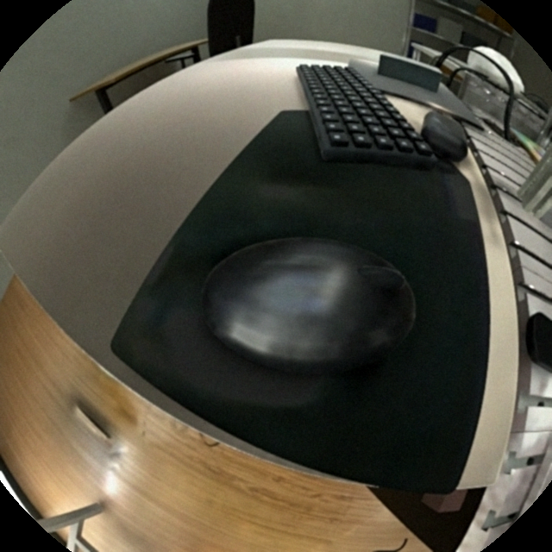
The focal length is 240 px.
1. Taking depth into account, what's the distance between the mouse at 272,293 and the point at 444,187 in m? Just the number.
0.169
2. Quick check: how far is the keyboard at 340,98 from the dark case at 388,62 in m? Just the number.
0.258
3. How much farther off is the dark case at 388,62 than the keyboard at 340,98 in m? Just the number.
0.081
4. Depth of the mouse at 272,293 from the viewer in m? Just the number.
0.077
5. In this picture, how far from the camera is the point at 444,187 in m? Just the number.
0.145
